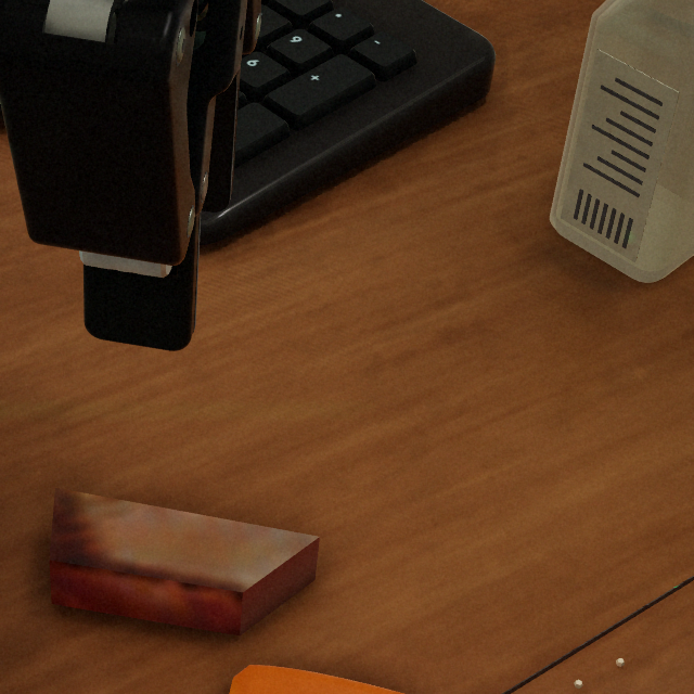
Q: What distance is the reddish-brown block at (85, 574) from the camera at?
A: 390 mm.
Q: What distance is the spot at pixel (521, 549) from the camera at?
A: 425 mm.
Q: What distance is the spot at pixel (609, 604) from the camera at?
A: 415 mm.
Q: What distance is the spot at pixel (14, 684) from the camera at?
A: 383 mm.
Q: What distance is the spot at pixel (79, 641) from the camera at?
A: 393 mm.
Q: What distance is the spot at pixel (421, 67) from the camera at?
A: 550 mm.
